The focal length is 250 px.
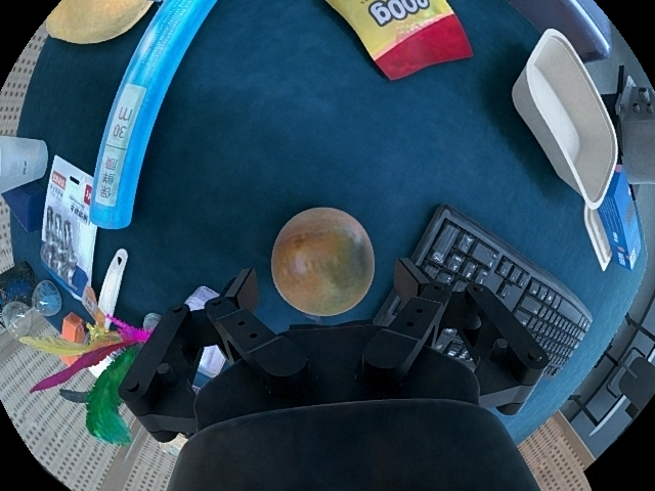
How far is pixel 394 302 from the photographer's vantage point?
0.209 meters

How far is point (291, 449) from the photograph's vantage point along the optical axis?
2.2cm

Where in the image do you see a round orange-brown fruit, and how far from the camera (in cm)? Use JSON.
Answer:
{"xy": [317, 269], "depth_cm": 14.7}

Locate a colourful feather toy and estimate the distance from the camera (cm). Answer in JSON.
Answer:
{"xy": [108, 343], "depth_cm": 16.6}

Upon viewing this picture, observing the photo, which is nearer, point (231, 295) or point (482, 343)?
point (482, 343)

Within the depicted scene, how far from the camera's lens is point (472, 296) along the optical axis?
0.094m

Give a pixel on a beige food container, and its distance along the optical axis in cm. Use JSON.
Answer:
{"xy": [550, 95], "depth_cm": 16.6}

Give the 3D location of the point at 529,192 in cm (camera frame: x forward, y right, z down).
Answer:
(20.2, 21.7, -5.7)

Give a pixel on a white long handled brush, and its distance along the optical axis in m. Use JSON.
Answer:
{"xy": [113, 283], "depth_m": 0.198}

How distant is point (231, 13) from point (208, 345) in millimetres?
257

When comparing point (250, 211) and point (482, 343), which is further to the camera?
point (250, 211)

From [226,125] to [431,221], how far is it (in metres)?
0.189

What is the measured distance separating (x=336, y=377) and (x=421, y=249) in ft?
0.526

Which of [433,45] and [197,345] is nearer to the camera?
[197,345]

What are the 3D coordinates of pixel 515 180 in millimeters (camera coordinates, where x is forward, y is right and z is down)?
(198, 191, -66)

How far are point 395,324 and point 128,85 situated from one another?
0.761 feet

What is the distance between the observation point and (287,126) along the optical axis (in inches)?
7.05

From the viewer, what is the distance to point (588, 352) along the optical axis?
32.1 cm

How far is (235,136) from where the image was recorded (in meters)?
0.179

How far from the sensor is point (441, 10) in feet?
0.430

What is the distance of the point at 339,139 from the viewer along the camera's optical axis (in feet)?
0.605
